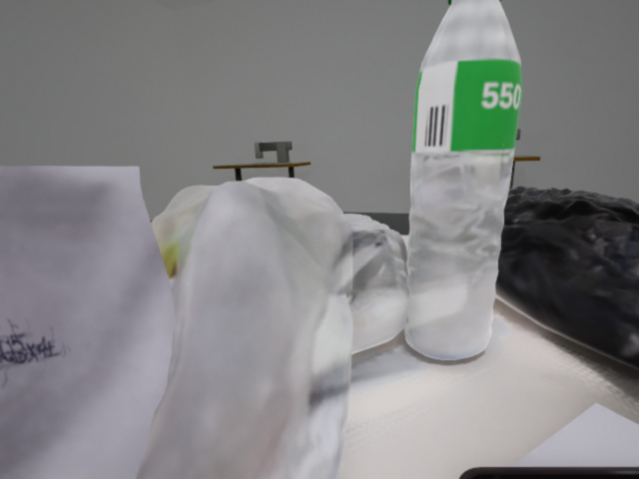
Distance (the clear water bottle at pixel column 441, row 286, the point at column 476, row 104): 3.9 inches.
the point at column 96, row 172 z distance from camera: 6.4 inches.
distance from camera to the point at column 476, row 104: 6.6 inches.
the point at column 491, row 469 to the point at column 210, row 329 dist: 4.5 inches.
